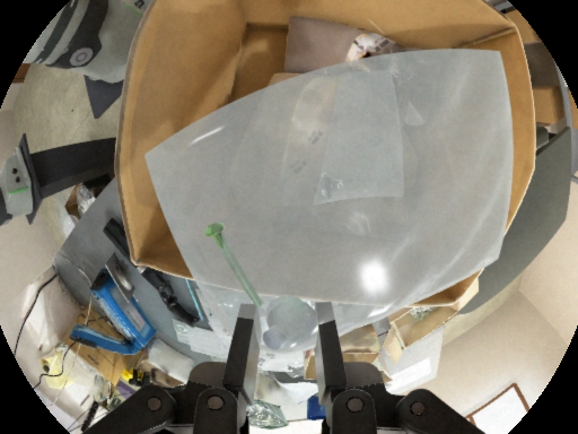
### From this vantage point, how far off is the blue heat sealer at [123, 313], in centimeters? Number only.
36.5

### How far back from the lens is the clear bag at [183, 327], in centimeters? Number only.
42.6

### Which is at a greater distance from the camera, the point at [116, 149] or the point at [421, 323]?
point at [421, 323]

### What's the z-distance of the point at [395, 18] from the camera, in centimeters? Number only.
13.9

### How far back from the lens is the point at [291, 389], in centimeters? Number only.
52.7

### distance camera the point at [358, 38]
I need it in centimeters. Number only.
17.8

